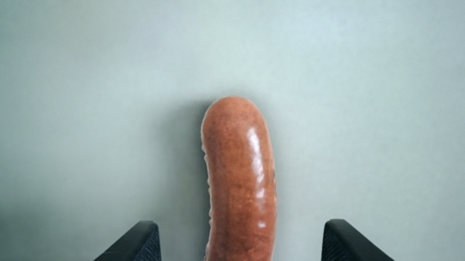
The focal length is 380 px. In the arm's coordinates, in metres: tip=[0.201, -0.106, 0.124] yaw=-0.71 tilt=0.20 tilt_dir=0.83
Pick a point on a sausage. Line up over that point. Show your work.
Sausage: pixel (253, 168)
Where the gripper would land: (240, 217)
Error right in the picture ~ 0.005 m
Error up in the picture ~ 0.019 m
Picture right, in the arm's axes = (cos(yaw), sin(yaw)) = (cos(-0.71), sin(-0.71)) = (0.758, -0.652)
Picture up, in the arm's axes = (-sin(yaw), cos(yaw)) = (0.652, 0.758)
Move = error right * picture right + error up * picture up = 0.005 * (0.758, -0.652) + 0.019 * (0.652, 0.758) = (0.016, 0.011) m
New position = tip + move = (0.201, -0.106) + (0.016, 0.011) = (0.217, -0.095) m
Distance to move = sqrt(0.016**2 + 0.011**2) = 0.019 m
Already lined up (within 0.02 m)? 0.019 < 0.02, so yes
